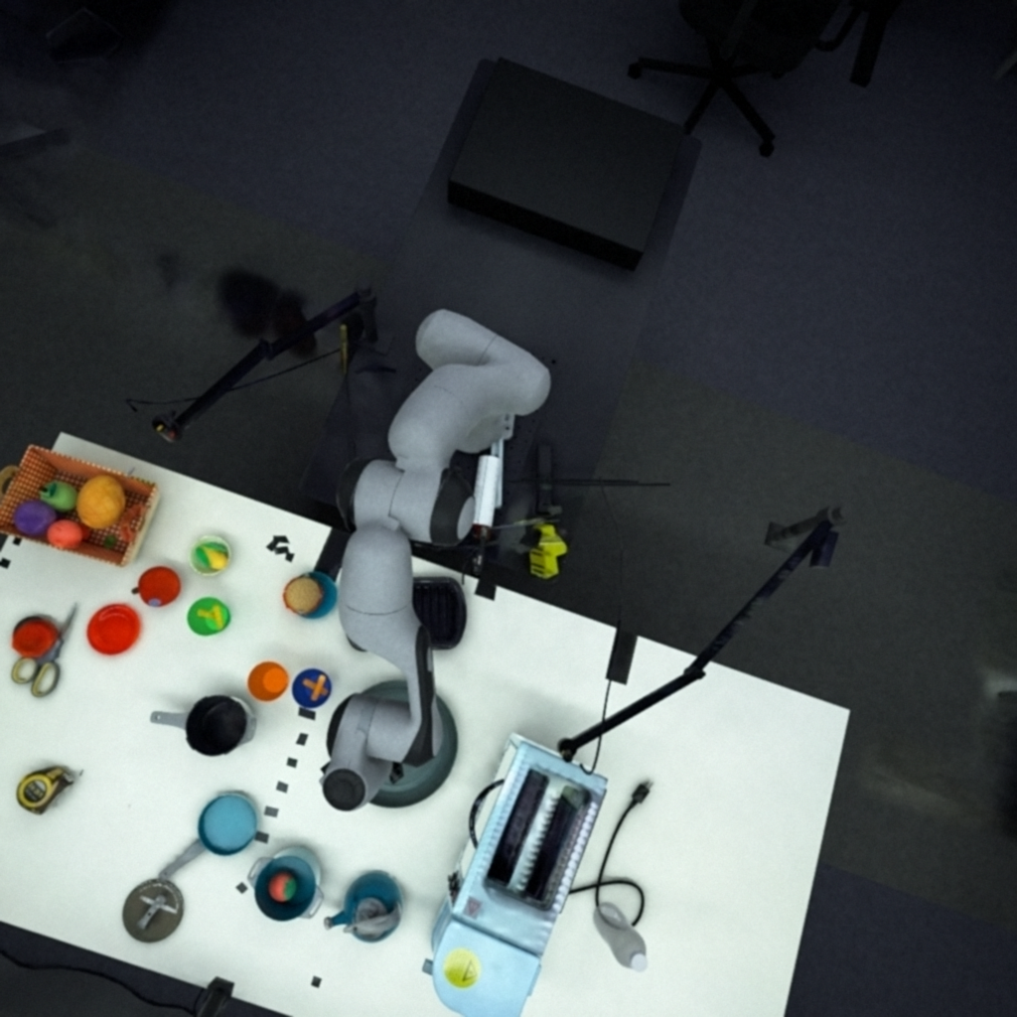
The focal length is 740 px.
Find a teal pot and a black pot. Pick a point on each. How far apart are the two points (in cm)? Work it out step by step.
Teal pot: at (306, 883), depth: about 146.4 cm
Black pot: at (209, 736), depth: about 149.8 cm
Difference in the image plane: about 34.8 cm
Depth difference = 149.8 - 146.4 = 3.4 cm
Distance = sqrt(difference in the image plane^2 + depth difference^2) = sqrt(34.8^2 + 3.4^2) = 35.0 cm
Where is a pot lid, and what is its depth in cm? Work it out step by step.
Location: (141, 922)
Edge pixels: (132, 889), (174, 931)
Apparent size = sqrt((174 - 132)^2 + (931 - 889)^2) = 59 px
True size: about 11.3 cm
Distance from the camera = focal length * true size / apparent size = 740 * 11.3 / 59 = 141.7 cm
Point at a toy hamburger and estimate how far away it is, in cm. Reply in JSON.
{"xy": [302, 601], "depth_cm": 150.8}
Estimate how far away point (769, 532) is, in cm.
169.0
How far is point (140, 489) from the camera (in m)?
1.544
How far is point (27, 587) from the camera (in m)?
1.520
